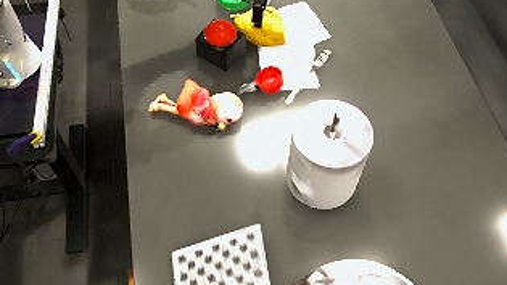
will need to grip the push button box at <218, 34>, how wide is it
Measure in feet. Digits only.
0.4

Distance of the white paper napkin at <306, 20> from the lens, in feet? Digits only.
5.1

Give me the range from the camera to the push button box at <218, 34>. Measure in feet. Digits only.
4.5

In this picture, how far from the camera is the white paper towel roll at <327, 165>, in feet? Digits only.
3.4

